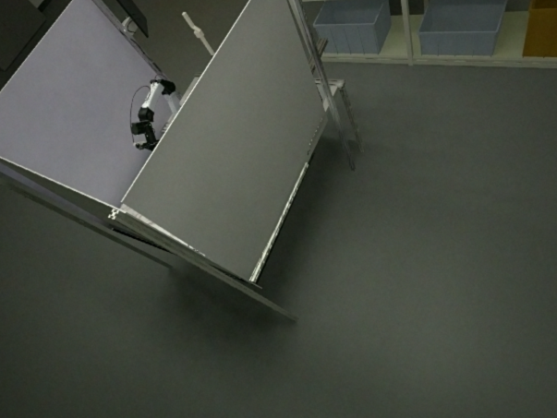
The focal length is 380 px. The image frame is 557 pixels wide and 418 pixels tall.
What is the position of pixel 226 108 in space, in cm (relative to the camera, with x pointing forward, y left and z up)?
(149.8, 20.6, 39.9)

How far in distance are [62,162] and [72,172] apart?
0.277ft

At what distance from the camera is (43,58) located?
2.043 meters

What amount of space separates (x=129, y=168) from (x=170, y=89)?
662 mm

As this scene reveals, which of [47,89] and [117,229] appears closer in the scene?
[47,89]

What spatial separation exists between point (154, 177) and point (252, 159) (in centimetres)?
56.0

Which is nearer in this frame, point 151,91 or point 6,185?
point 6,185

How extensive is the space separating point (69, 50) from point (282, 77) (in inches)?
50.54

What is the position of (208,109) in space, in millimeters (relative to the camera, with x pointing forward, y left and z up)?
(1413, 263, 373)

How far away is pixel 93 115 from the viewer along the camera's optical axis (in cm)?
234.6

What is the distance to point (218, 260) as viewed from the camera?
1.731m

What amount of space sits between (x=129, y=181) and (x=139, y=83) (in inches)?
26.53

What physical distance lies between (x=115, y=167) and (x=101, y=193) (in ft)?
0.649

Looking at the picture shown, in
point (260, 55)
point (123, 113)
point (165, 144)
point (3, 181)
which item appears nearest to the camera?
point (165, 144)

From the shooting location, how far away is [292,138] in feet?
6.597

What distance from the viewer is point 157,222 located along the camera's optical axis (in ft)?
4.446

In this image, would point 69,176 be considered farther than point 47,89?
Yes

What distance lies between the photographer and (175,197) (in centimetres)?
139.4

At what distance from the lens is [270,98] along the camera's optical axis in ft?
5.682

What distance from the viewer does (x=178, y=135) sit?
1326mm

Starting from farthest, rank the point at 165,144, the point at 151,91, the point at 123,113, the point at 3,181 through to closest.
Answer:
the point at 123,113
the point at 151,91
the point at 3,181
the point at 165,144

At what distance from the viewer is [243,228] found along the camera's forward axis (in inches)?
72.25

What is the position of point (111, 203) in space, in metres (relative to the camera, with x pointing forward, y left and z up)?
(2.596, 1.143, 0.038)
